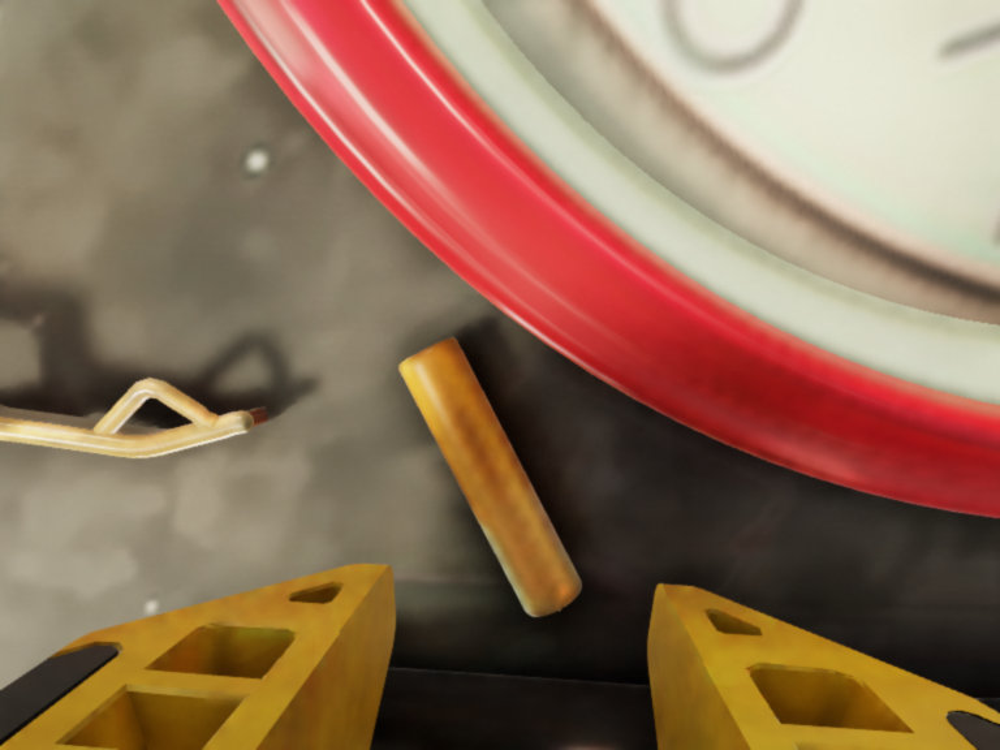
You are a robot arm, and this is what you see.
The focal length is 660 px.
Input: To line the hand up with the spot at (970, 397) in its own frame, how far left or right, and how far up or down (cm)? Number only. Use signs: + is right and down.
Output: +5.4, -3.2
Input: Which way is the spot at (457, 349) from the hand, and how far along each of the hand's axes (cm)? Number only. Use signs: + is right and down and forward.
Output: -1.1, -2.7, +2.5
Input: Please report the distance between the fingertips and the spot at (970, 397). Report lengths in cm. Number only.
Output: 6.3
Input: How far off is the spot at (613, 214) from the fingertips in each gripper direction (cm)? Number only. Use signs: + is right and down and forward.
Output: +1.0, -5.3, +0.7
